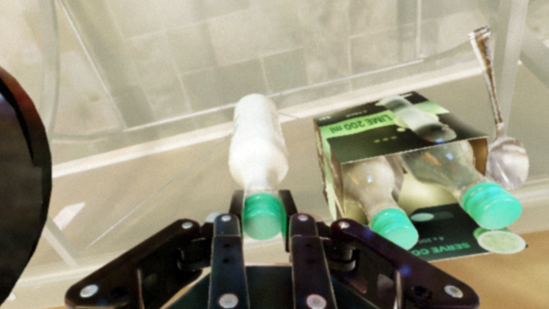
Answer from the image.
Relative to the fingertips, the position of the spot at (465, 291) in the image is lower.
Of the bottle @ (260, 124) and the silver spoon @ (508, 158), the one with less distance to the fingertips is the bottle.
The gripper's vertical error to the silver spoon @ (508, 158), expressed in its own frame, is 1.5 cm down.
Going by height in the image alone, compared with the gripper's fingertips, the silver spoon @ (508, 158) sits higher.
